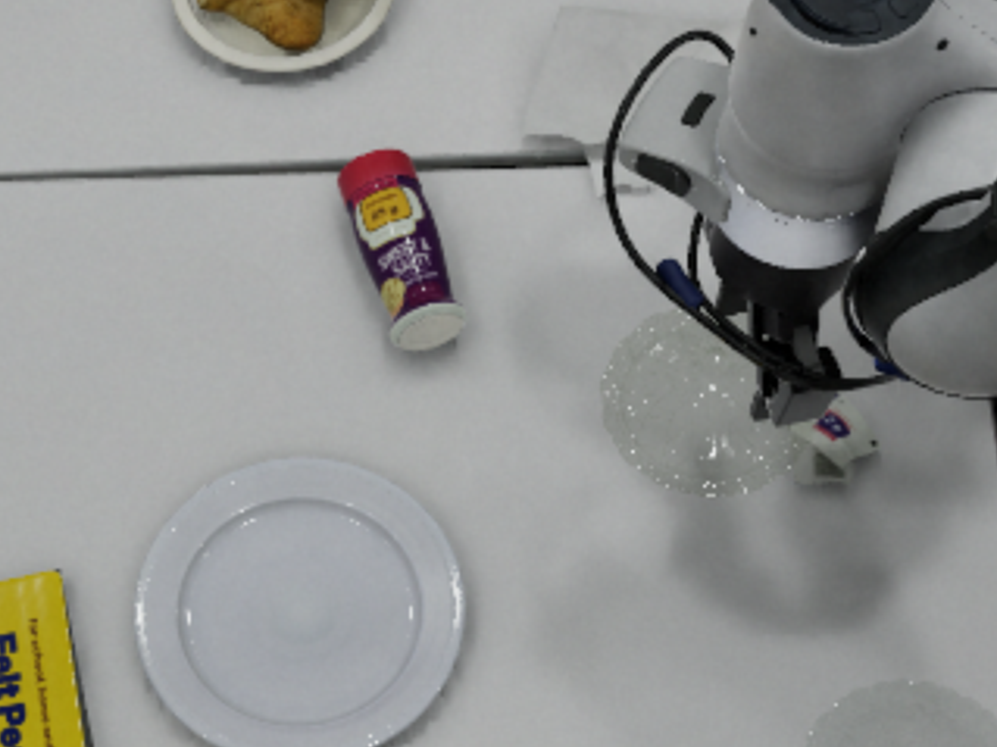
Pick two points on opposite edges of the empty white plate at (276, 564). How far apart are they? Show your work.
Physical size ~ 18.9 cm
Edge pixels: (134, 611), (464, 611)
Size in pixels = 464 - 134 = 330 px
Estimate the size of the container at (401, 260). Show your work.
Physical size ~ 10.9 cm
Edge pixels: (377, 178), (434, 346)
Size in pixels = sqrt((434 - 377)**2 + (346 - 178)**2) = 177 px
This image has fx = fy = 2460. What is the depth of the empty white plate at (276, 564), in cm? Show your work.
Depth = focal length * physical size / size in pixels = 2460 * 18.9 / 330 = 140.9 cm
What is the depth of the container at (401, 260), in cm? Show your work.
Depth = focal length * physical size / size in pixels = 2460 * 10.9 / 177 = 151.5 cm
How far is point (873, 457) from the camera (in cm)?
145.3
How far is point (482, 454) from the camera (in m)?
1.463
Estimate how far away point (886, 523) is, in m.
1.432
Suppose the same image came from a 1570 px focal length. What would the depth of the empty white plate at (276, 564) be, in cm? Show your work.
Depth = focal length * physical size / size in pixels = 1570 * 18.9 / 330 = 89.9 cm
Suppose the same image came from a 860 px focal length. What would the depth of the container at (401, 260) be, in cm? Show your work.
Depth = focal length * physical size / size in pixels = 860 * 10.9 / 177 = 53.0 cm
